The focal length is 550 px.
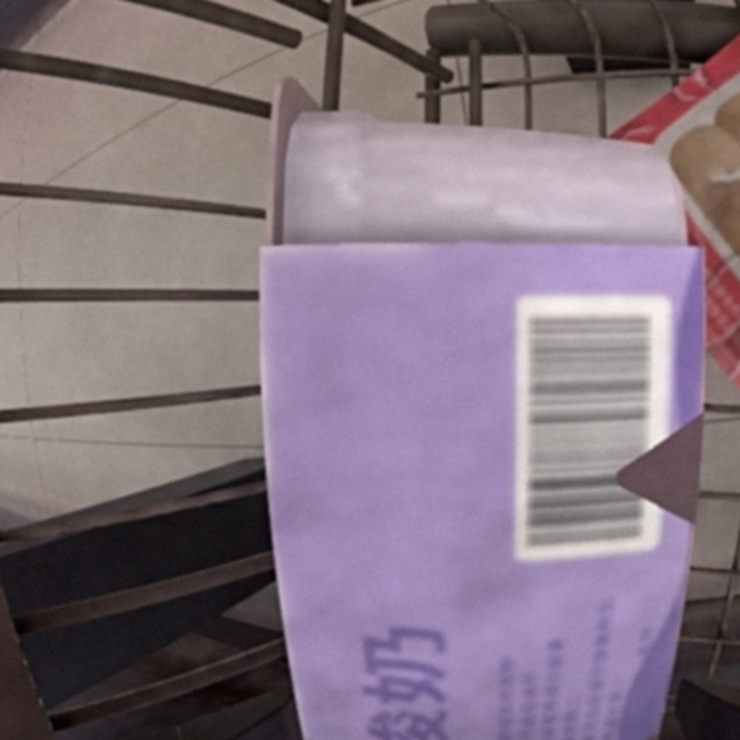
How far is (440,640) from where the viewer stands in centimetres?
7.7

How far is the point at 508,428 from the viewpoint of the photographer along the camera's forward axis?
0.07 meters

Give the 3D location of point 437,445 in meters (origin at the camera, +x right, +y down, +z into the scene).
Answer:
(0.009, 0.010, 0.074)

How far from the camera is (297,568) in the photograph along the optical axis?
7.9cm

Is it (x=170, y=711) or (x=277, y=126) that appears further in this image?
(x=170, y=711)

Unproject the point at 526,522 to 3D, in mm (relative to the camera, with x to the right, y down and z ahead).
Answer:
(22, 22, 74)

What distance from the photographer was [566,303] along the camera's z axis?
0.07 meters

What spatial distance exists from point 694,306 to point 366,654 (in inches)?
2.84

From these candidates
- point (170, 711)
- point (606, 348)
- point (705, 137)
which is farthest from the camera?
point (170, 711)

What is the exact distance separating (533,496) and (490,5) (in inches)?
6.76

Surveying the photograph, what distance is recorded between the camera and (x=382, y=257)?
0.07m

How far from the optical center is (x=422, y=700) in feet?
0.26

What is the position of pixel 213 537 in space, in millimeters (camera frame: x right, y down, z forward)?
(-181, 190, 593)

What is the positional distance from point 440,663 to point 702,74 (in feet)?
0.60

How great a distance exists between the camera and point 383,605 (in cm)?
7.8

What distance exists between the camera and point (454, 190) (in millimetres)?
75

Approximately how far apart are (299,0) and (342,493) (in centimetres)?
14.3

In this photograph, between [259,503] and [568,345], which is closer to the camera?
[568,345]

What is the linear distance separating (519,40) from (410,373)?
0.17 metres

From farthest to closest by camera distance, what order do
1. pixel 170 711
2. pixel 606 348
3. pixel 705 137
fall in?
pixel 170 711, pixel 705 137, pixel 606 348

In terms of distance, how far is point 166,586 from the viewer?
0.427 ft

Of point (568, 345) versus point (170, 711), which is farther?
point (170, 711)

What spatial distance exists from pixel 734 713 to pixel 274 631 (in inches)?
35.83
